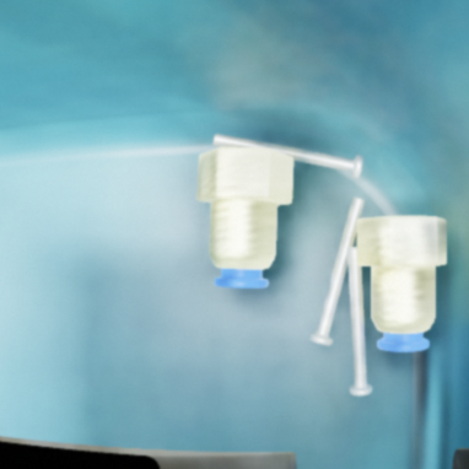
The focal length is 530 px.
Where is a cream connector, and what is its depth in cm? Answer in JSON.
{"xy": [247, 171], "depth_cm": 9.5}
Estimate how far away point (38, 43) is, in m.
0.069
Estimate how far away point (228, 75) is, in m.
0.089
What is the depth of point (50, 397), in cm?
10.9
